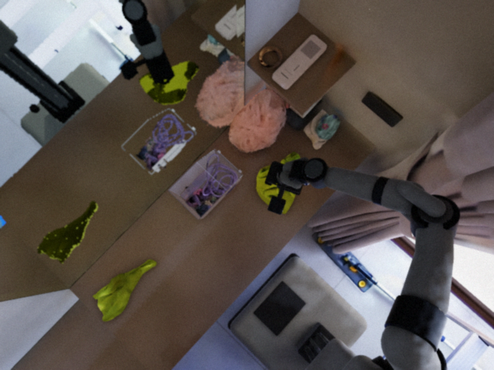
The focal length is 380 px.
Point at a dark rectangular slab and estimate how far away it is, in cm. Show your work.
Position in the image: (372, 97)
Edge pixels: (365, 95), (398, 122)
Size in the image = sqrt((398 - 365)**2 + (122 - 95)**2) = 43 px
True size ~ 11.8 cm
Depth = focal length * true size / size in the image = 380 * 11.8 / 43 = 104.3 cm
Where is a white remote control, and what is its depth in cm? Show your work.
Position in the image: (293, 69)
Edge pixels: (277, 84), (320, 39)
Size in the image = sqrt((320 - 277)**2 + (84 - 39)**2) = 62 px
True size ~ 16.2 cm
Depth = focal length * true size / size in the image = 380 * 16.2 / 62 = 99.3 cm
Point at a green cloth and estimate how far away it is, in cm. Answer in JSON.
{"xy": [111, 302], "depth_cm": 114.4}
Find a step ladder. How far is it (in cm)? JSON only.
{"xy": [471, 356], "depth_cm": 150.8}
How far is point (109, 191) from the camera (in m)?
0.89
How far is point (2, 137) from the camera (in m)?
0.49
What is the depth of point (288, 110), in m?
1.25
